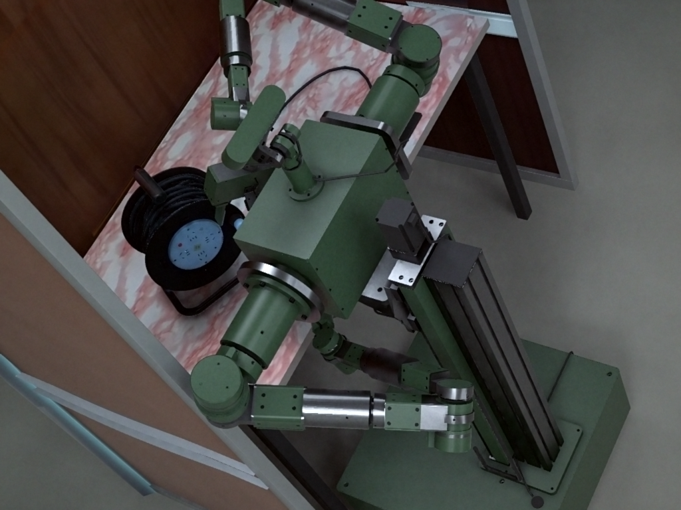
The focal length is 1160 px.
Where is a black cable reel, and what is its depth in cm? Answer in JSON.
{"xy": [180, 211], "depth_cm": 231.9}
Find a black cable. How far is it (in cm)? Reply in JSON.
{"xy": [286, 103], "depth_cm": 276.8}
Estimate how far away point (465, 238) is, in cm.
330.6
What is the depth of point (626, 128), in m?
3.33
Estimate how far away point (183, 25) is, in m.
2.87
